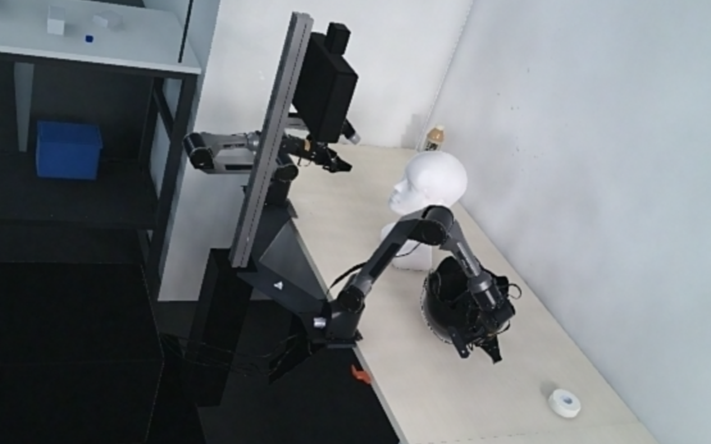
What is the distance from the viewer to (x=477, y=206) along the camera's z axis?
109.03 inches

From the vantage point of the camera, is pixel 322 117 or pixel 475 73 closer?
pixel 322 117

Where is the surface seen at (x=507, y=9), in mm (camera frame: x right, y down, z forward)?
(496, -695, 2651)

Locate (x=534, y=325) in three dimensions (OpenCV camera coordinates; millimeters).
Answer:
(514, 298, 2351)

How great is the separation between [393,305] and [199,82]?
40.98 inches

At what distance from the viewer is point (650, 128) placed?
211.8 centimetres

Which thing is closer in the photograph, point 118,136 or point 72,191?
point 72,191

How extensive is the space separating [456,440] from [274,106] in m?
0.880

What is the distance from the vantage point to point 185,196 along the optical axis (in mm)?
2859

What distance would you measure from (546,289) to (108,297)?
4.191 ft

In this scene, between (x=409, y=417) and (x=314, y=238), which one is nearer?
(x=409, y=417)

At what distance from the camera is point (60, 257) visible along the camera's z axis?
10.290 ft

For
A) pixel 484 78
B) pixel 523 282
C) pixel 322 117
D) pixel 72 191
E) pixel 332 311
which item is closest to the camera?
pixel 322 117

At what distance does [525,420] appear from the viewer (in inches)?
78.33

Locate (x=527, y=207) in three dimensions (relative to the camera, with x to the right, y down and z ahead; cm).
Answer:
(53.2, -4.4, 253.8)

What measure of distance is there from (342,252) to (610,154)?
0.794 metres

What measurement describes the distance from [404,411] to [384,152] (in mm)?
1336

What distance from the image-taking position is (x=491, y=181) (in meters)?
2.704

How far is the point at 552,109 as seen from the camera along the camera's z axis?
2447 mm

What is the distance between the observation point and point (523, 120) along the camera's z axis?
2.566 metres

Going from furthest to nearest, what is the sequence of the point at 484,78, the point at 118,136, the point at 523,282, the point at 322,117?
the point at 118,136 → the point at 484,78 → the point at 523,282 → the point at 322,117

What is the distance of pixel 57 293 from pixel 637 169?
156.2 cm

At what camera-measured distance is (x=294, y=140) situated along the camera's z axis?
2340 millimetres
